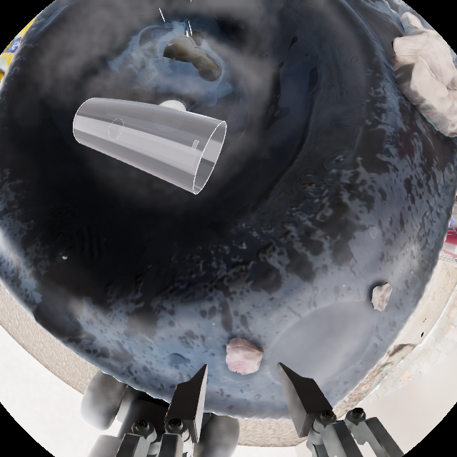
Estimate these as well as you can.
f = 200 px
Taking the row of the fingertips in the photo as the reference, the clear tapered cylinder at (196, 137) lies above it.
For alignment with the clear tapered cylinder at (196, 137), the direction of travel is left.
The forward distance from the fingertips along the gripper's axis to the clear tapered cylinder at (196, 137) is 48 millimetres.
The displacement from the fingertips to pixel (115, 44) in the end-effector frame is 186 millimetres left, 385 millimetres up and 28 millimetres forward.
